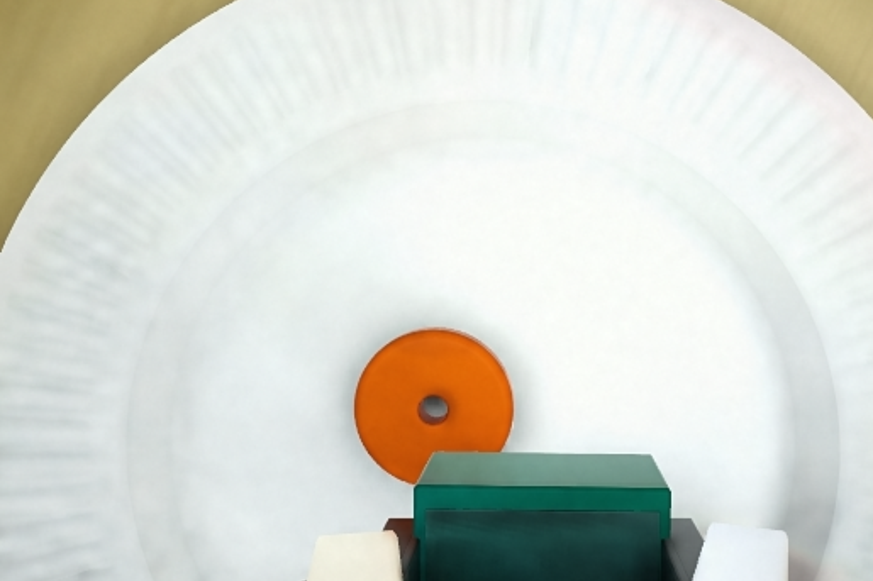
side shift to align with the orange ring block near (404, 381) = 31 mm left.
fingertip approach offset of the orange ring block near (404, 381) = 53 mm.
